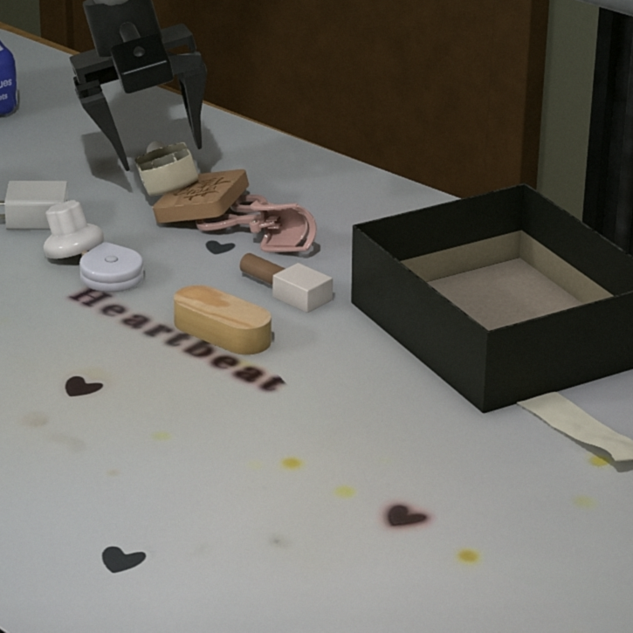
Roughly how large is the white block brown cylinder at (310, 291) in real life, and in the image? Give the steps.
Physical size ≈ 5.0 cm
Edge pixels: (273, 275), (331, 300)
Apparent size = √((331 − 273)² + (300 − 275)²) = 63 px
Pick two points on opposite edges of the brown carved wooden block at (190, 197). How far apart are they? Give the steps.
Physical size ≈ 7.5 cm
Edge pixels: (156, 201), (244, 191)
Apparent size = √((244 − 156)² + (201 − 191)²) = 89 px
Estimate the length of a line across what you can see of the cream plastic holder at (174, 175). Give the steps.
Physical size ≈ 4.7 cm
Edge pixels: (139, 174), (192, 157)
Apparent size = √((192 − 139)² + (174 − 157)²) = 56 px
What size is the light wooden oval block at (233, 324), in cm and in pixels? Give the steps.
Physical size ≈ 8.3 cm
Edge pixels: (173, 300), (271, 339)
Apparent size = √((271 − 173)² + (339 − 300)²) = 105 px
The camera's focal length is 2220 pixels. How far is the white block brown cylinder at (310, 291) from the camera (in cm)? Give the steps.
Depth = focal length × physical size ÷ apparent size = 2220 × 5.0 ÷ 63 = 176.2 cm
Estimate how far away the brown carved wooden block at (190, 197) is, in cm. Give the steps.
Depth = focal length × physical size ÷ apparent size = 2220 × 7.5 ÷ 89 = 187.1 cm
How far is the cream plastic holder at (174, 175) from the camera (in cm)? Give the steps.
Depth = focal length × physical size ÷ apparent size = 2220 × 4.7 ÷ 56 = 186.3 cm
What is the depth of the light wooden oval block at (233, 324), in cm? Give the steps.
Depth = focal length × physical size ÷ apparent size = 2220 × 8.3 ÷ 105 = 175.5 cm
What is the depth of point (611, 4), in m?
1.851
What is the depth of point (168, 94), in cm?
211.8
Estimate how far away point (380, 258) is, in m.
1.704
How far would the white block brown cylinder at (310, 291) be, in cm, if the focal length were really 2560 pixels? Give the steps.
Depth = focal length × physical size ÷ apparent size = 2560 × 5.0 ÷ 63 = 203.2 cm
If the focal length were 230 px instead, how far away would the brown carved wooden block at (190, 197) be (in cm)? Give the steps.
Depth = focal length × physical size ÷ apparent size = 230 × 7.5 ÷ 89 = 19.4 cm
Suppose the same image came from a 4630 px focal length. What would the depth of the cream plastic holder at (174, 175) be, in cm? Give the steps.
Depth = focal length × physical size ÷ apparent size = 4630 × 4.7 ÷ 56 = 388.6 cm
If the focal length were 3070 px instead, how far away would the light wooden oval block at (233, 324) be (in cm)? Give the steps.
Depth = focal length × physical size ÷ apparent size = 3070 × 8.3 ÷ 105 = 242.7 cm
